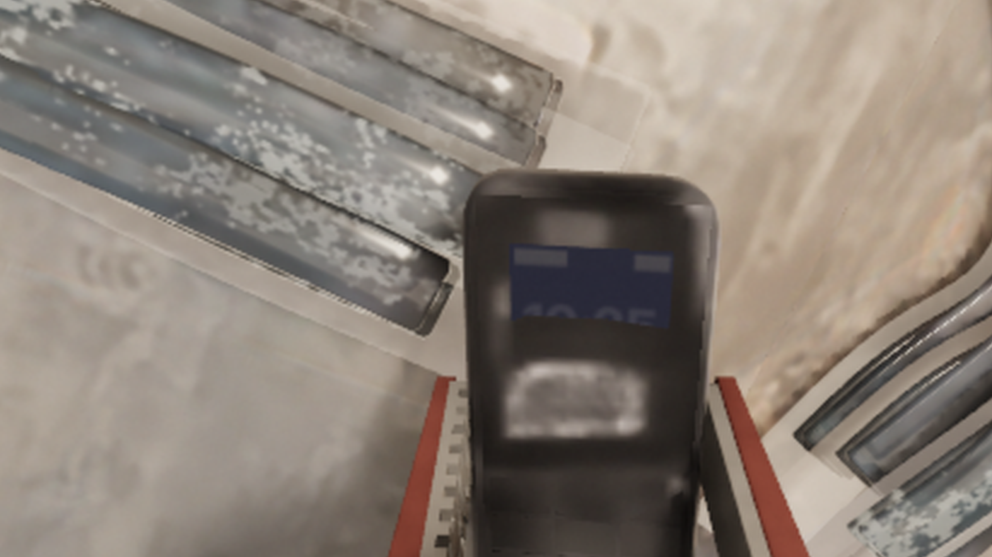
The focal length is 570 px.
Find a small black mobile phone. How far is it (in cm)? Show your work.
Position in the image: (621, 331)
Endpoints: (468, 412), (704, 425)
Apparent span = sqrt((704 - 468)^2 + (425 - 412)^2) = 236 px
Physical span: about 4.6 cm
Depth = focal length * physical span / apparent span = 570 * 4.6 / 236 = 11.1 cm
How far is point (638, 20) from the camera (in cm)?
17.3
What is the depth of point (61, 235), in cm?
17.1
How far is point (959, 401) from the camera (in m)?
0.182
